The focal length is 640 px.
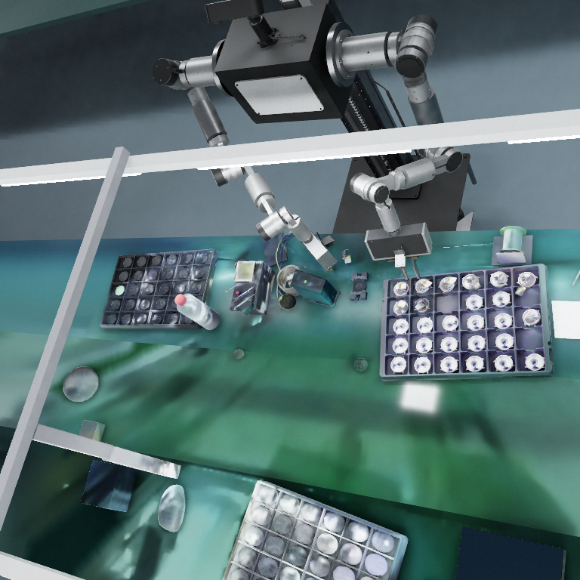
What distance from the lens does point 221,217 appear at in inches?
131.89

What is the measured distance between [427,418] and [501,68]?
6.417 ft

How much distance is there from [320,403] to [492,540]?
0.592 metres

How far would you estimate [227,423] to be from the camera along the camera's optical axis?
1.952 metres

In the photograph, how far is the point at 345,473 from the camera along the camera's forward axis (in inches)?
67.93

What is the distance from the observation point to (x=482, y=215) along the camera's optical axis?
2.686m

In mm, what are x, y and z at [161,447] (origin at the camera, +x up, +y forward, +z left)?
(-502, 2025, 411)

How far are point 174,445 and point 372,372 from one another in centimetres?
68.1

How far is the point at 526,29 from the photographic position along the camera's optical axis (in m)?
2.967

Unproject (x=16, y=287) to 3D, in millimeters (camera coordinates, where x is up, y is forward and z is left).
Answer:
(11, 2671, 1151)

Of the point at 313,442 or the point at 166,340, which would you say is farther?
the point at 166,340

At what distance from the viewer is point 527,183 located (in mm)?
2653

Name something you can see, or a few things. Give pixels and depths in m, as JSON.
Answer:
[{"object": "green reel", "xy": [513, 244], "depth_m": 1.699}, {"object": "translucent bottle", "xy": [192, 308], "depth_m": 1.985}, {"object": "dark compartment tray", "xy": [144, 291], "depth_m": 2.306}]

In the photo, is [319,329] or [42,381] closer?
[42,381]

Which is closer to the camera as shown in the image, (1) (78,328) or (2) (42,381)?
(2) (42,381)

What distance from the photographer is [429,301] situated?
5.928 ft

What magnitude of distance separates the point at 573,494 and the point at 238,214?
2.235m

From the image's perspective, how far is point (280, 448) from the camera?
1839 millimetres
